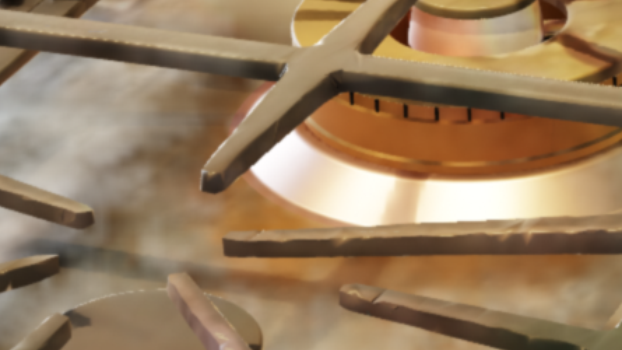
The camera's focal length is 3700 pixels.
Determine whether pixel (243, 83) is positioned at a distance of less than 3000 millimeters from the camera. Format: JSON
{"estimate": true}
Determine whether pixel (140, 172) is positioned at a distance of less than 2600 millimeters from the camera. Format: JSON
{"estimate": true}
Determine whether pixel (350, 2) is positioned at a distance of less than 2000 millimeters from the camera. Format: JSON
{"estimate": true}
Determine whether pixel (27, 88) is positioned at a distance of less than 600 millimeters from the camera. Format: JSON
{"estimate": false}
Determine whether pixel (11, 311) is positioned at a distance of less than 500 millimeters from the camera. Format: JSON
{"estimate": false}
